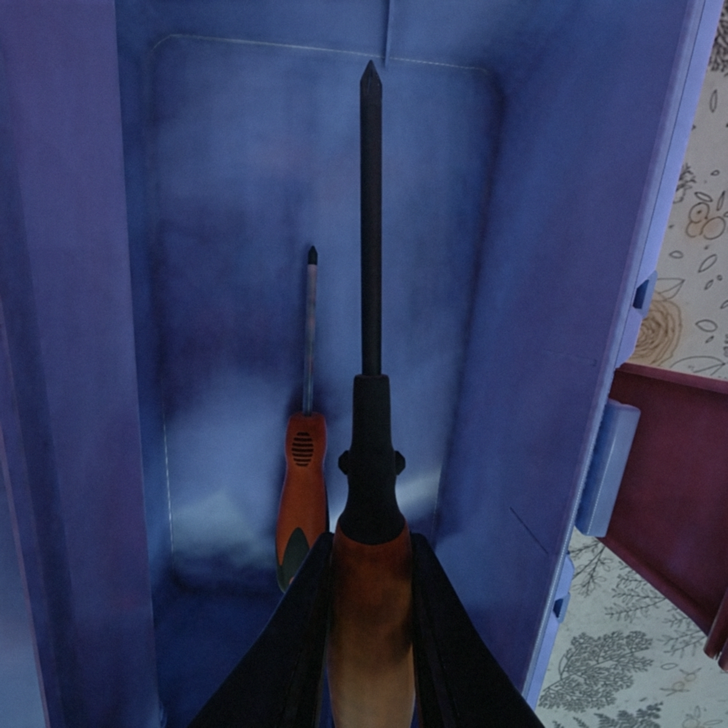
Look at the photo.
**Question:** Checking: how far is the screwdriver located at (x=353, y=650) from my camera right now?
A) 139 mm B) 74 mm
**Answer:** B

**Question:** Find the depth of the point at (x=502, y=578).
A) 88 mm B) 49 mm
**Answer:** A

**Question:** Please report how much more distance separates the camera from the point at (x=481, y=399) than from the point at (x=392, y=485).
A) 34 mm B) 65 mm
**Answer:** A

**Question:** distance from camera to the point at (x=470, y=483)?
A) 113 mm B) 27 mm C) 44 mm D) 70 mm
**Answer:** A

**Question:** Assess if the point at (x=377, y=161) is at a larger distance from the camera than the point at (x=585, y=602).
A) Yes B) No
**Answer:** B

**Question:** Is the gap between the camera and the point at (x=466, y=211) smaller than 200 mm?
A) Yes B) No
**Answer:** A

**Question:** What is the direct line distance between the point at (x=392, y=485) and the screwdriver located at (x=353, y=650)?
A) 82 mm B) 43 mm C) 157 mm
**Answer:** B

